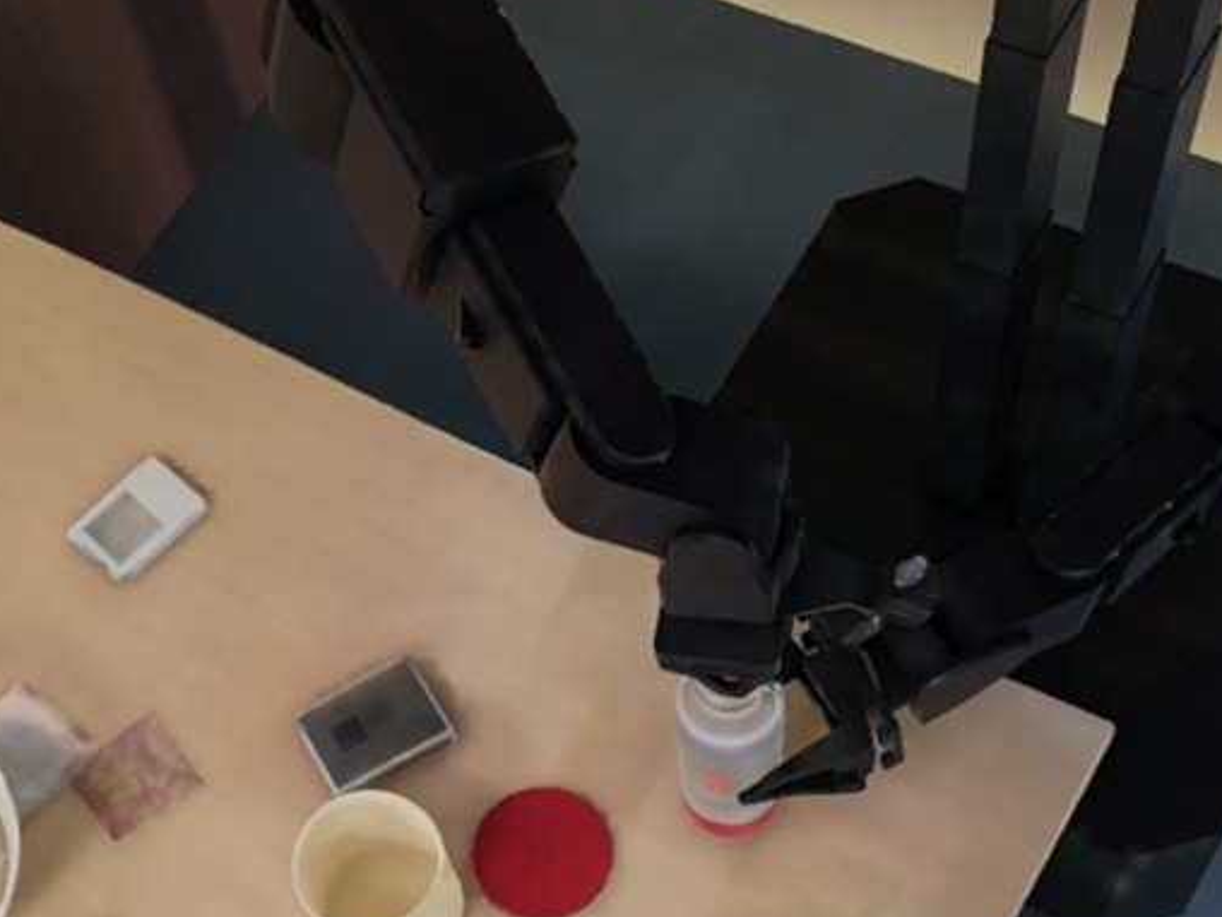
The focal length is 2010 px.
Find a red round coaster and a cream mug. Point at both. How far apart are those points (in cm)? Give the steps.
Red round coaster: pixel (508, 853), depth ≈ 132.1 cm
Cream mug: pixel (347, 884), depth ≈ 133.1 cm
Gap across the image ≈ 10.8 cm
Depth gap = 133.1 − 132.1 = 1.0 cm
Total distance = √(gap across the image² + depth gap²) = √(10.8² + 1.0²) = 10.8 cm
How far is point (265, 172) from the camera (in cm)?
259.7
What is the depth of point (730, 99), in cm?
251.5
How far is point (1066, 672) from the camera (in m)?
1.827
